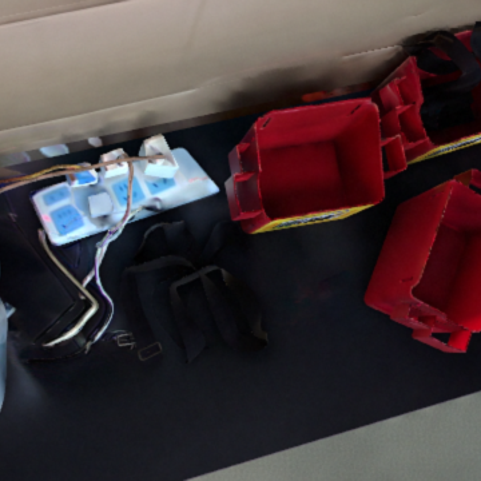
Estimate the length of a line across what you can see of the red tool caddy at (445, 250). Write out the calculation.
Real size ~ 22.0 cm
Opposite edges: (414, 338), (476, 169)
Size in pixels = sqrt((476 - 414)**2 + (338 - 169)**2) = 180 px
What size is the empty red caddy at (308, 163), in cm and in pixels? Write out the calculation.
Real size ~ 21.7 cm
Opposite edges: (231, 177), (403, 148)
Size in pixels = sqrt((403 - 231)**2 + (177 - 148)**2) = 174 px
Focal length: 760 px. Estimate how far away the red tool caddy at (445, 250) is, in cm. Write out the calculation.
Depth = focal length * real size / size in pixels = 760 * 22.0 / 180 = 92.9 cm
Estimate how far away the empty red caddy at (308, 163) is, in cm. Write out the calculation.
Depth = focal length * real size / size in pixels = 760 * 21.7 / 174 = 94.8 cm
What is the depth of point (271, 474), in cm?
169.5
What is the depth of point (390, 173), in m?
0.91
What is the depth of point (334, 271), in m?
1.00
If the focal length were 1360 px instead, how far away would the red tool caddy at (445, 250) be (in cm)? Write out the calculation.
Depth = focal length * real size / size in pixels = 1360 * 22.0 / 180 = 166.2 cm
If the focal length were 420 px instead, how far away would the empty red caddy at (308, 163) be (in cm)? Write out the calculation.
Depth = focal length * real size / size in pixels = 420 * 21.7 / 174 = 52.4 cm
